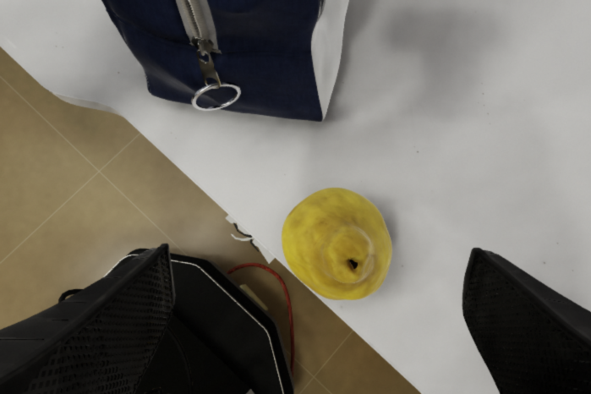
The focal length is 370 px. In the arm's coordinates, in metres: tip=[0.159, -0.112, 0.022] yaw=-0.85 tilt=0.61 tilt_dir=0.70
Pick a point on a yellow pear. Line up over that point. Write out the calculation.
Yellow pear: at (354, 235)
Going straight down, the gripper lands at: (315, 272)
Offset right in the picture ≈ 0.019 m
Offset up in the picture ≈ 0.019 m
Picture right, in the arm's axes = (cos(yaw), sin(yaw)) = (cos(-0.85), sin(-0.85)) = (0.660, -0.751)
Picture up, in the arm's axes = (-sin(yaw), cos(yaw)) = (0.751, 0.660)
Move = offset right × picture right + offset up × picture up = 0.019 × (0.660, -0.751) + 0.019 × (0.751, 0.660) = (0.027, -0.002) m
Goal = tip + move = (0.159, -0.112) + (0.027, -0.002) = (0.186, -0.114) m
Length of the move = √(0.027² + (-0.002)²) = 0.027 m
Lined up already (within 0.02 m)? 0.027 ≥ 0.02, so no
